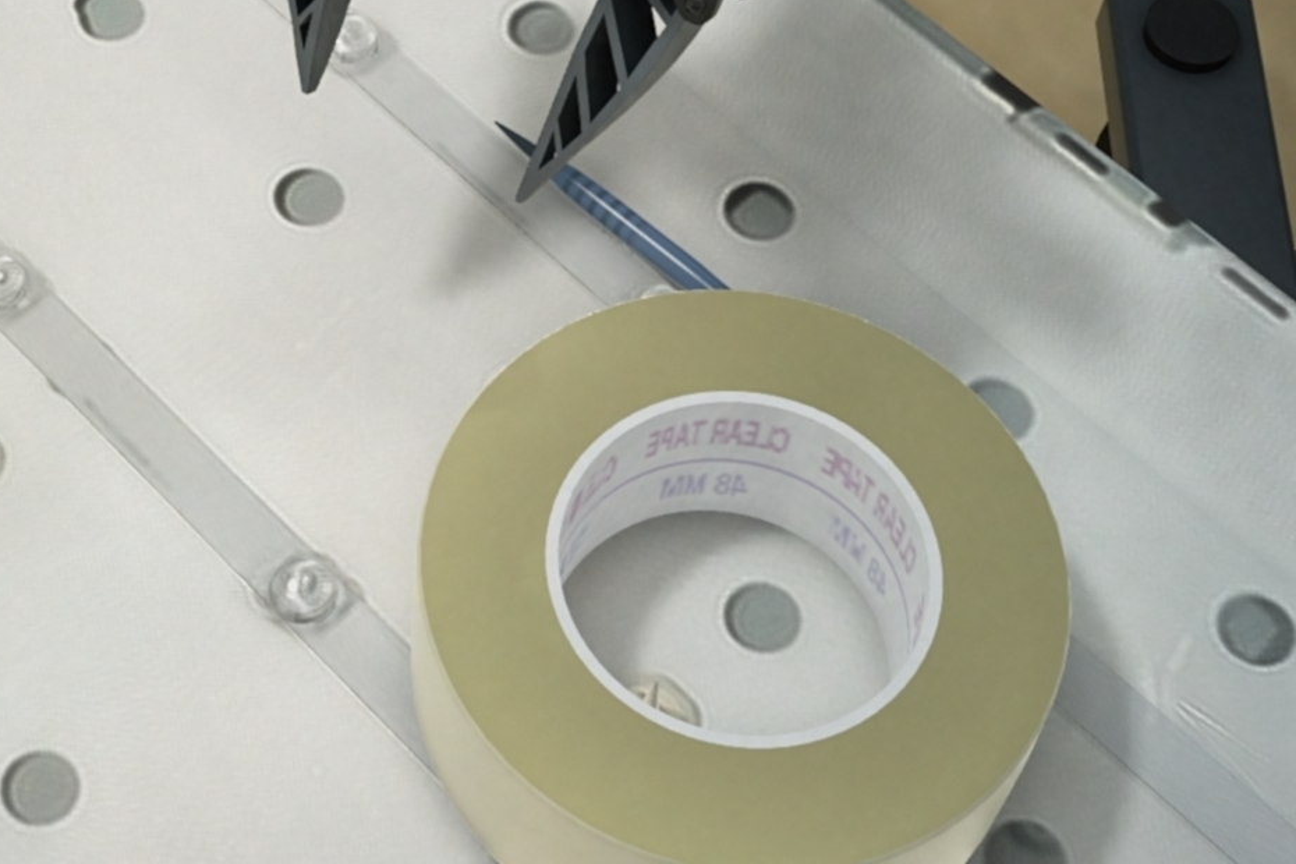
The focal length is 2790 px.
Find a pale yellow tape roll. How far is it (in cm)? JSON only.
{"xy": [615, 404], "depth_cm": 59.0}
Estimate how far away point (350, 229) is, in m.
0.674
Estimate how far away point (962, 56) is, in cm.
68.6
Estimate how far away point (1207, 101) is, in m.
1.645
